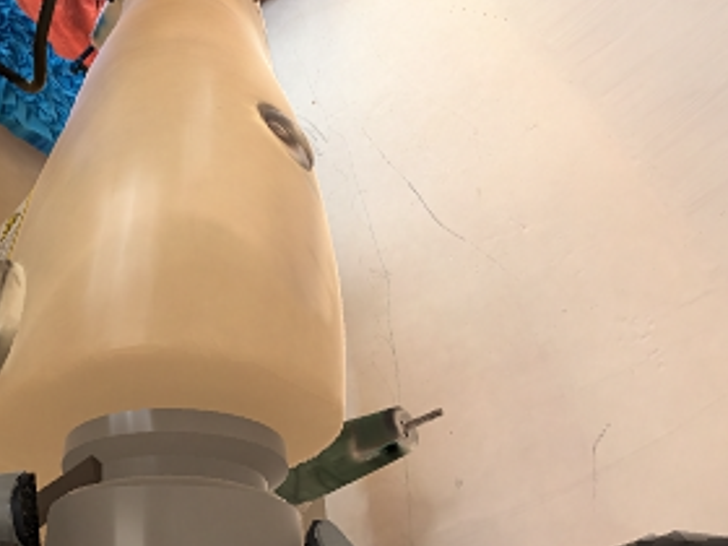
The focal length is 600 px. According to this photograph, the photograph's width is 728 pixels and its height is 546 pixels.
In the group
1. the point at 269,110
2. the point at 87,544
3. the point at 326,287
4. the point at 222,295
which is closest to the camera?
the point at 87,544

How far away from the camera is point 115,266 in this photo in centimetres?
15.2

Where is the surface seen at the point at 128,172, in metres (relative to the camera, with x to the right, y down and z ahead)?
(-0.071, -0.030, 0.172)

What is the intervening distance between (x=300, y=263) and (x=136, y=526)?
0.089m

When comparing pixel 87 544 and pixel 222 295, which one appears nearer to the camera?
pixel 87 544

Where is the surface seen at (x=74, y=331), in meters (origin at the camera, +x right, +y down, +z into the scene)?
(-0.074, 0.017, 0.145)

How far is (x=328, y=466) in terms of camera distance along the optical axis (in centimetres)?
42.5

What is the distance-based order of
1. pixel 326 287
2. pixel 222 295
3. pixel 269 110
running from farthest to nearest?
pixel 269 110 → pixel 326 287 → pixel 222 295

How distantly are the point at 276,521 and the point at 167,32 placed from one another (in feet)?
0.670

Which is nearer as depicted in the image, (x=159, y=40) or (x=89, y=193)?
(x=89, y=193)

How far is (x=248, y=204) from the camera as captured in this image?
0.576 ft

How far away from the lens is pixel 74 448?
0.499 ft

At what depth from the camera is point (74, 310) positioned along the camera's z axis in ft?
0.487

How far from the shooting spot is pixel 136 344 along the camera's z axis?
141mm

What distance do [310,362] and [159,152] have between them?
0.261 feet

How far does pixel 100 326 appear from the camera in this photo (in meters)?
0.144

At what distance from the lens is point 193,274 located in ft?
0.503

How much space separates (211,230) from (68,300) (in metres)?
0.045

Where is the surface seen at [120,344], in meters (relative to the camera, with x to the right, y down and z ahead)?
(-0.059, 0.019, 0.140)

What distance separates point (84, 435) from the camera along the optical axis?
0.498 ft

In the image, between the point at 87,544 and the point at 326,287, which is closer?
the point at 87,544

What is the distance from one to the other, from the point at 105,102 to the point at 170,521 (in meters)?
0.159

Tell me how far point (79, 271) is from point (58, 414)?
45 millimetres
